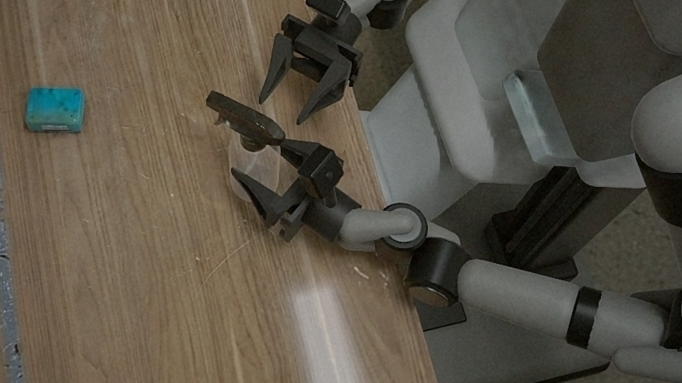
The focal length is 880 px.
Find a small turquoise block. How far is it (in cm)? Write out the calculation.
Pixel: (64, 107)
Edge pixels: (26, 108), (84, 110)
Span in pixels = sqrt((84 - 26)**2 + (110 - 108)**2) = 58 px
Actual span ~ 7.0 cm
Depth = focal length * actual span / span in pixels = 880 * 7.0 / 58 = 106.2 cm
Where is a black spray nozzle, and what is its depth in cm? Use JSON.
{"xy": [250, 133], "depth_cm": 95.5}
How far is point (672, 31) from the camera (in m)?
0.768
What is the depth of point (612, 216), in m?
1.458
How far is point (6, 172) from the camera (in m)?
1.099
